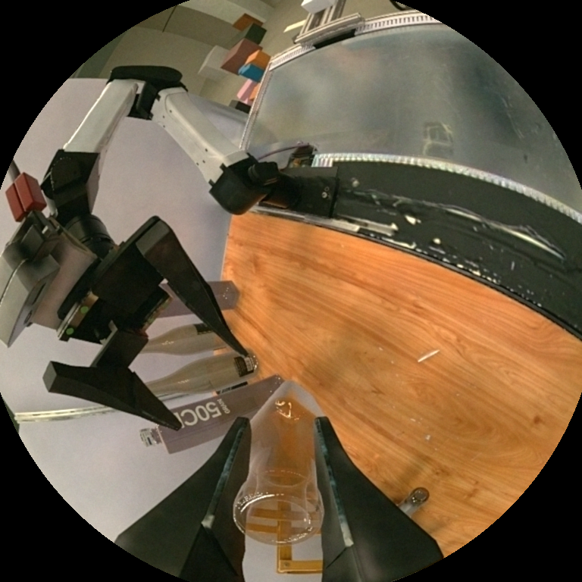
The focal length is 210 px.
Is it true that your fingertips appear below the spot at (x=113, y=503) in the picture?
No.
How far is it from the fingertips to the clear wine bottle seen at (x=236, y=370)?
The clear wine bottle seen at (x=236, y=370) is 39.7cm away.
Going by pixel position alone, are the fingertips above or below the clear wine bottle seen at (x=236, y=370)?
The fingertips appear below the clear wine bottle seen at (x=236, y=370) in the image.
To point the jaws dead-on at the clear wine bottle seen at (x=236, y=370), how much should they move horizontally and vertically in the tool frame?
The alignment correction needed for the clear wine bottle seen at (x=236, y=370) in gripper coordinates is 11.9cm left and 14.6cm down.
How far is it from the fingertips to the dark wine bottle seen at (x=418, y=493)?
The dark wine bottle seen at (x=418, y=493) is 27.4cm away.
